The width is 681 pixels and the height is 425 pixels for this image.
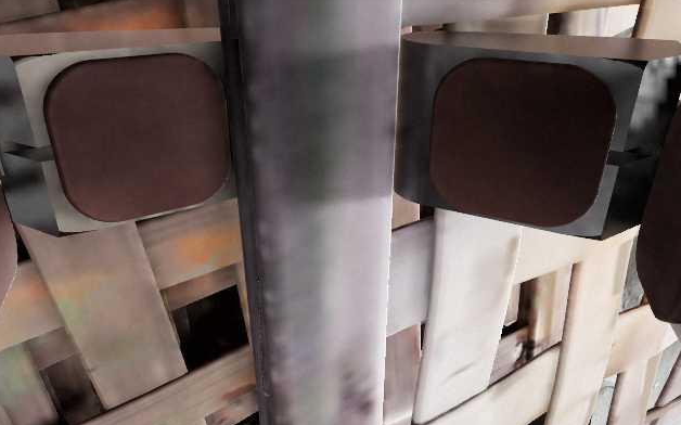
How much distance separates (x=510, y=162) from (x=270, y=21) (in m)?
0.049

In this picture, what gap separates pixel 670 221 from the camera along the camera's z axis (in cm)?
7.2

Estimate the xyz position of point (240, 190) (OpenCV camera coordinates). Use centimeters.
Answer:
(-2.1, -0.5, 10.8)

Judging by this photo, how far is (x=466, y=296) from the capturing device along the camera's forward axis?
5.91 inches

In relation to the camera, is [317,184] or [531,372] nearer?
[317,184]

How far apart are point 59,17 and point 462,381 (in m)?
0.175

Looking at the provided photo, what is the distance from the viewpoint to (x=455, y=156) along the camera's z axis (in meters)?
0.100

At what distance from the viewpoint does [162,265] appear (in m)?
0.215

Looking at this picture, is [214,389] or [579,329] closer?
[579,329]

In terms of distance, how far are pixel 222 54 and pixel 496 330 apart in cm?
12.1

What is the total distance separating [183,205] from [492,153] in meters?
0.061

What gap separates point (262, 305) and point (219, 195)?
25mm

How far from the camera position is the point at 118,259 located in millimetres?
203

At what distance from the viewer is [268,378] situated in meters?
0.123

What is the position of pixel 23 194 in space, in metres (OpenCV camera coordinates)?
(-0.059, -0.003, 0.097)

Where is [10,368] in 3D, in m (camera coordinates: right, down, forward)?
(-0.135, 0.064, 0.213)

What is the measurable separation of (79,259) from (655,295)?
0.189 meters

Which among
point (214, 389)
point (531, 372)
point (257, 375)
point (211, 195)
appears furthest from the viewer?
point (214, 389)

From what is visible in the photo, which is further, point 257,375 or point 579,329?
point 579,329

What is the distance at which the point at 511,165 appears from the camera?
0.096m

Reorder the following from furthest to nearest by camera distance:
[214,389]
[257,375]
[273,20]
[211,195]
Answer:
[214,389]
[257,375]
[211,195]
[273,20]

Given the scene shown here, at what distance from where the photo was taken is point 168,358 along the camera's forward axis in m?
0.234

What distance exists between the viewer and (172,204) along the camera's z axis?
0.103 metres
